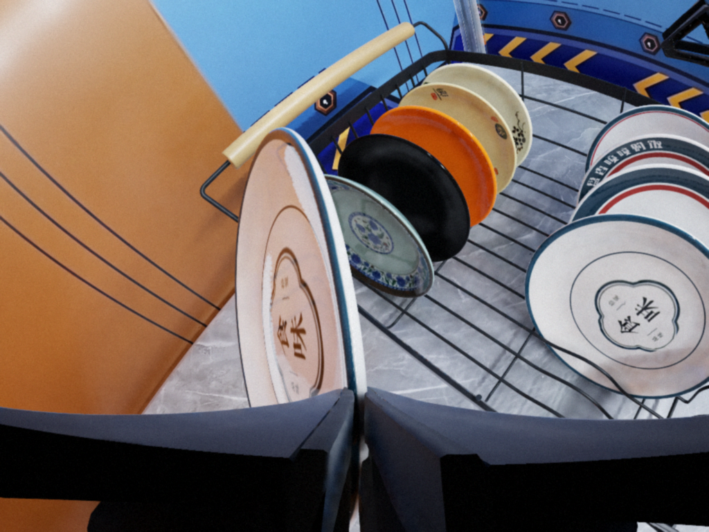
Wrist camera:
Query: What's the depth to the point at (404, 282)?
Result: approx. 30.5 centimeters
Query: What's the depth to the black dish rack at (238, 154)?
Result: approx. 23.3 centimeters
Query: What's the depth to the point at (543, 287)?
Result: approx. 21.3 centimeters
